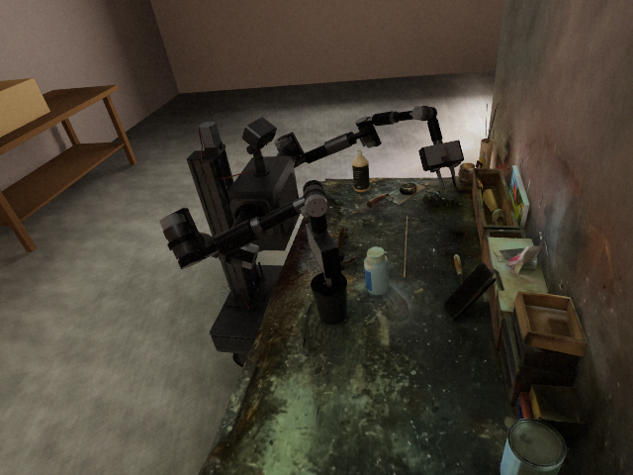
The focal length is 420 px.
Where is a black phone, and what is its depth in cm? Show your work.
Location: (454, 304)
Opposite edges: (447, 313), (490, 270)
Size in pixels = √((490 − 447)² + (313 − 270)²) = 61 px
True size ≈ 17.3 cm
Distance from the camera = focal length × true size / size in pixels = 420 × 17.3 / 61 = 119.1 cm
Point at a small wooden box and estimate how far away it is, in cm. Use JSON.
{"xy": [541, 314], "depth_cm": 91.2}
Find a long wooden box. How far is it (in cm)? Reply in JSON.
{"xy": [500, 183], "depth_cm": 155.8}
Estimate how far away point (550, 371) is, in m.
0.856
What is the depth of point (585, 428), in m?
0.796
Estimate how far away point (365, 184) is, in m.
1.793
